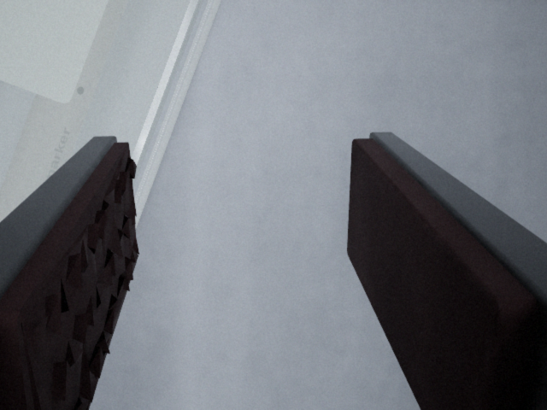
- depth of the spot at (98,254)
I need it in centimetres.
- The spot at (98,254) sits about 6.9 centimetres away.
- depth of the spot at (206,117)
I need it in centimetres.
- The spot at (206,117) sits about 15.8 centimetres away.
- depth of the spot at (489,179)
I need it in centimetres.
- The spot at (489,179) sits about 16.5 centimetres away.
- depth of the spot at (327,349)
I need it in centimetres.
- The spot at (327,349) sits about 16.2 centimetres away.
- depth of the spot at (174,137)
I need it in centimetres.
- The spot at (174,137) sits about 15.7 centimetres away.
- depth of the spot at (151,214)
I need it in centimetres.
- The spot at (151,214) sits about 15.7 centimetres away.
